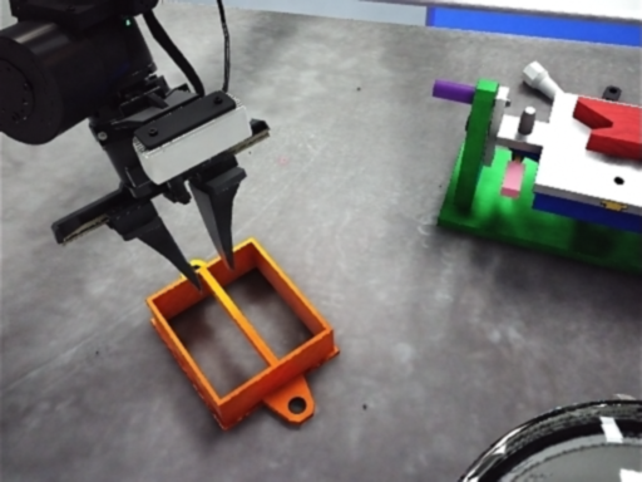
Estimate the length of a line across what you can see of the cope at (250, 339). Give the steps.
Real size ≈ 11.1 cm
Opposite edges: (190, 380), (308, 301)
Size in pixels = √((308 - 190)² + (380 - 301)²) = 142 px
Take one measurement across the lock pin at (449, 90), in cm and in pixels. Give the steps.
Real size ≈ 3.4 cm
Opposite edges: (432, 87), (473, 96)
Size in pixels = √((473 - 432)² + (96 - 87)²) = 42 px
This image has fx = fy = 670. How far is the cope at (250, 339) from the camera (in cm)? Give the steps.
Depth = focal length × real size / size in pixels = 670 × 11.1 / 142 = 52.4 cm
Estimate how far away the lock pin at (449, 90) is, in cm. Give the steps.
Depth = focal length × real size / size in pixels = 670 × 3.4 / 42 = 54.2 cm
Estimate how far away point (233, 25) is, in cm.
81.6
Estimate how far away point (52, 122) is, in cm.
36.8
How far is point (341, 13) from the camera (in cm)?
210.5
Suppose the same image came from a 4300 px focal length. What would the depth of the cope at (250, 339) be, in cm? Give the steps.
Depth = focal length × real size / size in pixels = 4300 × 11.1 / 142 = 336.1 cm
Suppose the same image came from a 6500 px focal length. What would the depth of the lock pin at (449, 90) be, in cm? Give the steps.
Depth = focal length × real size / size in pixels = 6500 × 3.4 / 42 = 526.2 cm
